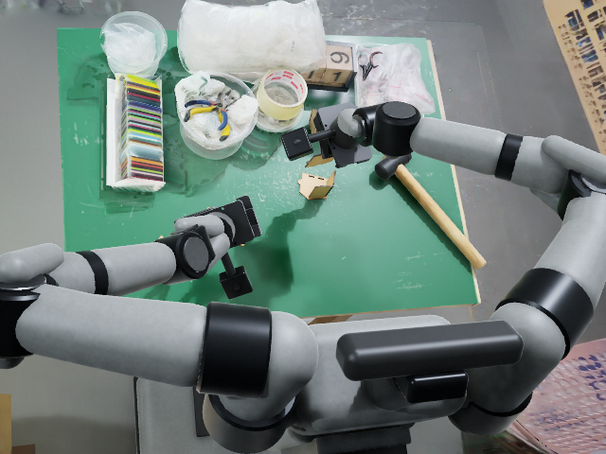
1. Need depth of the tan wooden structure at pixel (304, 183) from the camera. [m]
1.38 metres
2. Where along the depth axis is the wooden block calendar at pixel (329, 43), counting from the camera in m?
1.41 metres
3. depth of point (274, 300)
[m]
1.30 metres
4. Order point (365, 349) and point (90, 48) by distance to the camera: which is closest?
point (365, 349)
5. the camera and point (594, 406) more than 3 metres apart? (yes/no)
no
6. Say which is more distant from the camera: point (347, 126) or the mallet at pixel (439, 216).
the mallet at pixel (439, 216)
